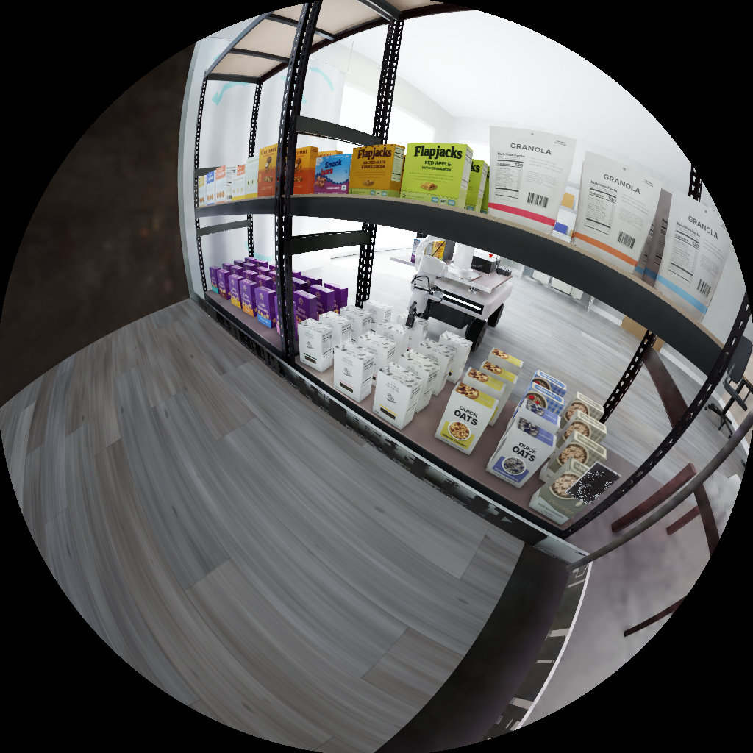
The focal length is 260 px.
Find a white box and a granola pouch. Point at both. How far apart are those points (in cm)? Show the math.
White box: pixel (392, 404), depth ~ 79.1 cm
Granola pouch: pixel (603, 200), depth ~ 26.7 cm
Difference in the image plane ~ 54.2 cm
Depth difference = 79.1 - 26.7 = 52.4 cm
Straight-line distance = sqrt(difference in the image plane**2 + depth difference**2) = sqrt(54.2**2 + 52.4**2) = 75.4 cm
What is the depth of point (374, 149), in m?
0.504
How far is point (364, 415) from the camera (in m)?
0.896
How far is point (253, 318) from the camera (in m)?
1.311
